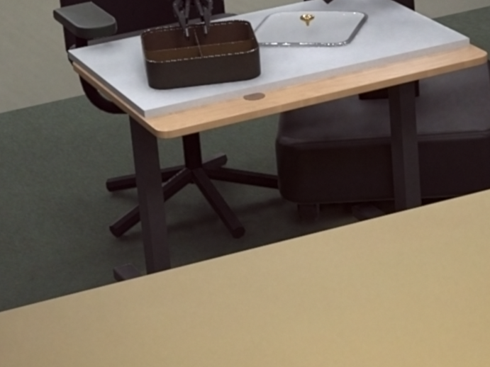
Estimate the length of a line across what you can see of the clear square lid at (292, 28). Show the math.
True span ≈ 25.3 cm
Edge pixels: (255, 28), (360, 28)
Apparent span = 360 − 255 = 105 px
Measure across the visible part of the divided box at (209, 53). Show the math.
True span ≈ 26.6 cm
Edge pixels: (143, 61), (259, 48)
Apparent span = √((259 − 143)² + (61 − 48)²) = 117 px
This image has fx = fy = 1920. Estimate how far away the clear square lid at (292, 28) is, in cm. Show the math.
Distance = focal length × true span ÷ apparent span = 1920 × 25.3 ÷ 105 = 462.6 cm
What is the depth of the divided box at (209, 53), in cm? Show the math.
Distance = focal length × true span ÷ apparent span = 1920 × 26.6 ÷ 117 = 436.5 cm
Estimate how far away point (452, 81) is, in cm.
510.2
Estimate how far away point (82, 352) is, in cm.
265.1
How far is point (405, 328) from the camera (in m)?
2.647
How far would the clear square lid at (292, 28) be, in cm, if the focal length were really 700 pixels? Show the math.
Distance = focal length × true span ÷ apparent span = 700 × 25.3 ÷ 105 = 168.7 cm
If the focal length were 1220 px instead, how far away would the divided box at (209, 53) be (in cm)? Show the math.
Distance = focal length × true span ÷ apparent span = 1220 × 26.6 ÷ 117 = 277.4 cm
